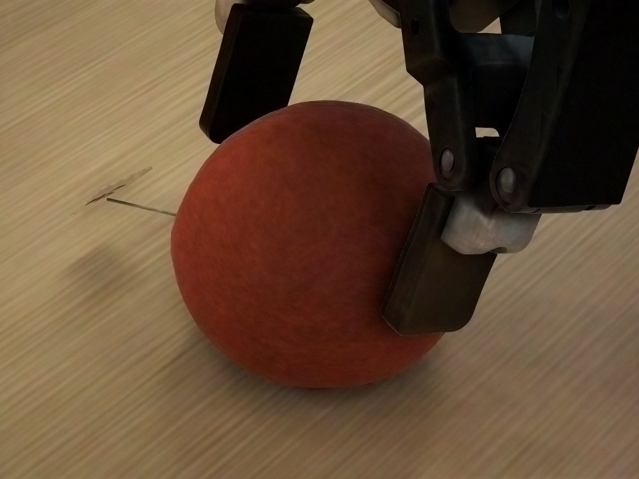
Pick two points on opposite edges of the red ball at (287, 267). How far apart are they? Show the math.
Actual size ≈ 6.5 cm
Endpoints: (229, 136), (341, 387)
Apparent size = sqrt((341 - 229)^2 + (387 - 136)^2) = 275 px
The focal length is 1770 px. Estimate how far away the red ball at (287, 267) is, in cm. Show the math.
Distance from the camera = focal length * actual size / apparent size = 1770 * 6.5 / 275 = 41.8 cm
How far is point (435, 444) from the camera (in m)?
0.432
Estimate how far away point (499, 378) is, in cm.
45.1
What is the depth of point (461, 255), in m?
0.392
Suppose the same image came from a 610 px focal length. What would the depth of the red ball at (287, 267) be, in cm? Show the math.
Distance from the camera = focal length * actual size / apparent size = 610 * 6.5 / 275 = 14.4 cm
